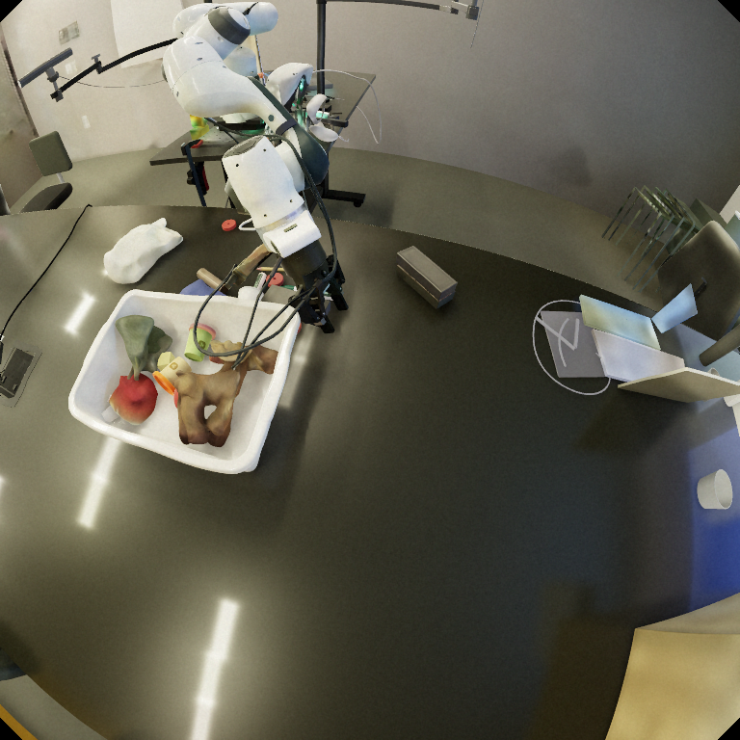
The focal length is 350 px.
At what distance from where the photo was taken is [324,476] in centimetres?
51.2

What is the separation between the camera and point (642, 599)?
40.7cm

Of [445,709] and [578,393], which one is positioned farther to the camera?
[578,393]

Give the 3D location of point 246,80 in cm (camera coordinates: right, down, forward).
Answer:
(-21.5, -50.2, 43.3)

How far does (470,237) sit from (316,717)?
217.5cm

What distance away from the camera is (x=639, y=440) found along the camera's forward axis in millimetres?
566

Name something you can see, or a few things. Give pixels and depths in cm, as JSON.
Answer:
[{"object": "white towel", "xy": [132, 262], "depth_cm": 65.3}, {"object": "upright rectangular panel", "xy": [630, 364], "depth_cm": 64.2}, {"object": "red rounded toy", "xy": [136, 392], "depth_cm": 50.4}, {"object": "eraser", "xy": [423, 274], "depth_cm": 66.1}]

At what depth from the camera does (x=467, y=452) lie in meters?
0.545

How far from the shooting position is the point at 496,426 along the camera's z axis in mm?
570

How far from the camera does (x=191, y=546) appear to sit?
1.436 feet

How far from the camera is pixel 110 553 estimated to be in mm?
408

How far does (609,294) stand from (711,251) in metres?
0.674

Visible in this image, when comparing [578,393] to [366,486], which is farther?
[578,393]

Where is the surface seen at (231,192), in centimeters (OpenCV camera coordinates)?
(-21.9, -28.2, 47.7)

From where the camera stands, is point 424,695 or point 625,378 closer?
point 424,695

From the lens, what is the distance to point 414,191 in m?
2.146

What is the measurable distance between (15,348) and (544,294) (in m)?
1.343

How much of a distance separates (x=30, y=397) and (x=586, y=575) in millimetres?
1164
